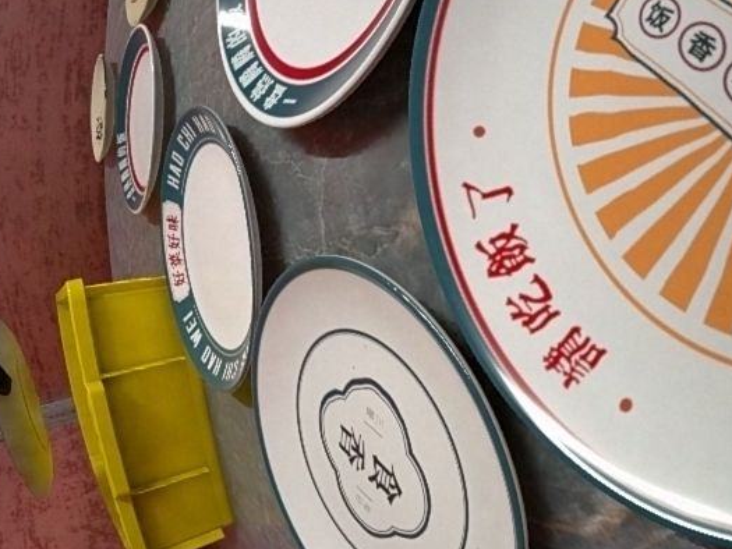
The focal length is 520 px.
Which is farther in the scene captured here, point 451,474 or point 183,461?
point 183,461

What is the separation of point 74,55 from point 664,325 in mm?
916

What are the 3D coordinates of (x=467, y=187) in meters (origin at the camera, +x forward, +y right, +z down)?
(0.141, 0.028, -0.024)

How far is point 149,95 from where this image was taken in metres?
0.440

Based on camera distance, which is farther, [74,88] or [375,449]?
[74,88]

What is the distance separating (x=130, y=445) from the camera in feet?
1.200

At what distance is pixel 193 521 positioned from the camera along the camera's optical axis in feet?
1.277

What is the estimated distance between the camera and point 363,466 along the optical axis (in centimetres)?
21.6

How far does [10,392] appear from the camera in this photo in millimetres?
370

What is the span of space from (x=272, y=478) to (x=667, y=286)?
23.2 centimetres

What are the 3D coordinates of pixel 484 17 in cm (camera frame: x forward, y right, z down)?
(12.9, 3.1, -7.1)

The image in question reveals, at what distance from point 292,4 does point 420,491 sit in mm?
217

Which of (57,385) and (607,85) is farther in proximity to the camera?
(57,385)

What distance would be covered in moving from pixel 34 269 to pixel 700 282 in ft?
2.963

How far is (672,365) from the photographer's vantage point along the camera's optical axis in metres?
0.102

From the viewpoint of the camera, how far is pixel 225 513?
1.336ft

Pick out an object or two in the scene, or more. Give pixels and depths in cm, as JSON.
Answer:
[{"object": "yellow plastic bin", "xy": [103, 325], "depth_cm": 36.3}, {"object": "white plate", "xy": [391, 461], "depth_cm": 19.8}]

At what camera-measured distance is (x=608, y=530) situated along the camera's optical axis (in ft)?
0.409
